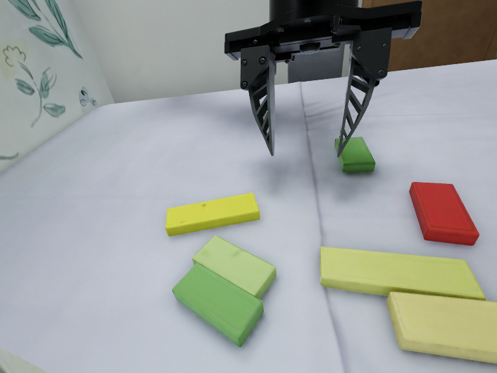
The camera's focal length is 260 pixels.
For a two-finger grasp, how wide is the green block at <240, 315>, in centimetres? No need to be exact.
3 centimeters
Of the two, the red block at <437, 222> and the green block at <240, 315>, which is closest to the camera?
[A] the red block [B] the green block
B
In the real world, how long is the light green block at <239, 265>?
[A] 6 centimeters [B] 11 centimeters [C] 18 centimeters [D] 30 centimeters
A
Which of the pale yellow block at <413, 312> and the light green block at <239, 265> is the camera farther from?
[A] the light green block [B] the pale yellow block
A
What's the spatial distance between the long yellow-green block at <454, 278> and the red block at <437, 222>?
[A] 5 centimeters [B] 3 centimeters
A
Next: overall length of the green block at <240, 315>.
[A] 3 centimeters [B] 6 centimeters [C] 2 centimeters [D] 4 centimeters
B
